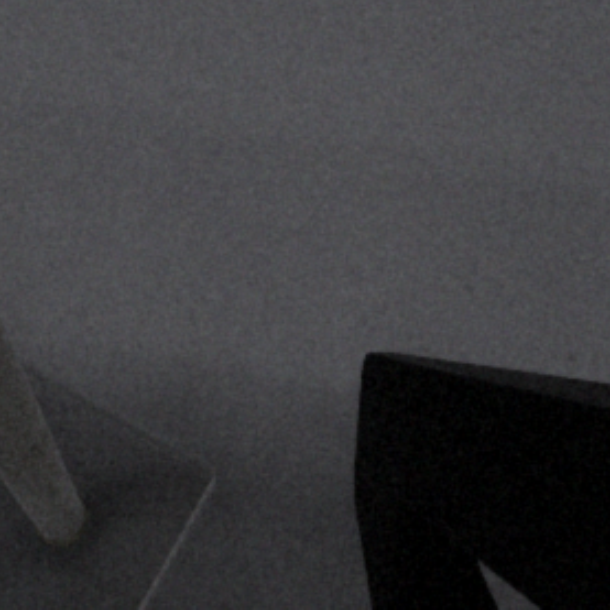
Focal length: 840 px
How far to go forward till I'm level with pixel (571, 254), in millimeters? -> 58mm
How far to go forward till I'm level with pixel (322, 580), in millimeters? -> 22mm
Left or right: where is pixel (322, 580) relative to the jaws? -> right
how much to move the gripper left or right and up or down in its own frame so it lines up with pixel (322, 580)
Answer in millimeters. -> right 19mm and down 35mm
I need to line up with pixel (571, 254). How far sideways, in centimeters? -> right 6.0cm
